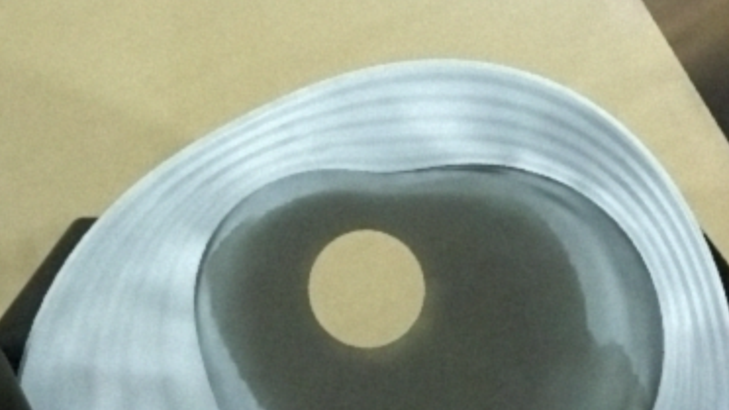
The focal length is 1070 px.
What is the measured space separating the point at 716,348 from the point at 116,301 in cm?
5.6

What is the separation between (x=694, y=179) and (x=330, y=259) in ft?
0.567

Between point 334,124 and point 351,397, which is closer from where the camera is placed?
point 334,124

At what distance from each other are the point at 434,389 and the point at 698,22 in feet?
3.677

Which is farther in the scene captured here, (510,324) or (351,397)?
(351,397)

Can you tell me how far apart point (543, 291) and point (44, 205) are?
38.0 centimetres

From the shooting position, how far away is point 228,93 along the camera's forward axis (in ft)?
1.636

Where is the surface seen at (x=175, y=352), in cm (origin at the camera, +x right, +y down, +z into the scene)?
(-1.8, 1.4, 10.1)

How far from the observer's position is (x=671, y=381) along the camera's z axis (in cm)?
10.1

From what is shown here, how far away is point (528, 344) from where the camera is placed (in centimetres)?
16.9

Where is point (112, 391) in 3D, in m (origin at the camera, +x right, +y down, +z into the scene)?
(-0.023, 0.017, 0.101)

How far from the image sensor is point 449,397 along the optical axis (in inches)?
7.95

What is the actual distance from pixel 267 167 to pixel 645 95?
422 millimetres

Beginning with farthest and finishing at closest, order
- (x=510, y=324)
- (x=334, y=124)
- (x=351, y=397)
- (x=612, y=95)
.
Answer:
(x=612, y=95) > (x=351, y=397) > (x=510, y=324) > (x=334, y=124)

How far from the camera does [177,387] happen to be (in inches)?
3.95

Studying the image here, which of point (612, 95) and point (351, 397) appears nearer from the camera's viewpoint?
point (351, 397)

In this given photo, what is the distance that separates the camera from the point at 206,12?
50.2 centimetres

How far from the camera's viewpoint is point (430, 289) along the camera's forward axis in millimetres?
355

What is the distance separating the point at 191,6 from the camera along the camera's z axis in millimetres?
502

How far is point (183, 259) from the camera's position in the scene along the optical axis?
101mm

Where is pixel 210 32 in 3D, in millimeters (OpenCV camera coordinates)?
(-73, -82, 501)

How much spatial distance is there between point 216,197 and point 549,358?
66mm

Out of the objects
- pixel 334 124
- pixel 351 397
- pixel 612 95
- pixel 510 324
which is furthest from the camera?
pixel 612 95
